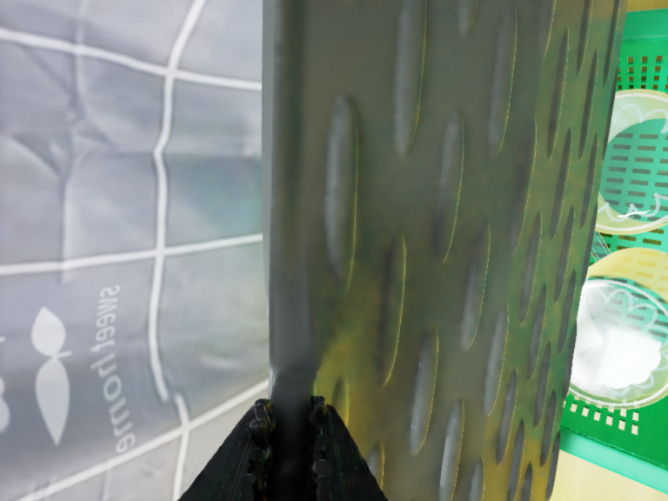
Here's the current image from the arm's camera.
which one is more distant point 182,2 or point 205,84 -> It's point 205,84.
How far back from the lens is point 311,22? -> Looks like 3.9in.
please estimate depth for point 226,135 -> It's about 16.5in away.
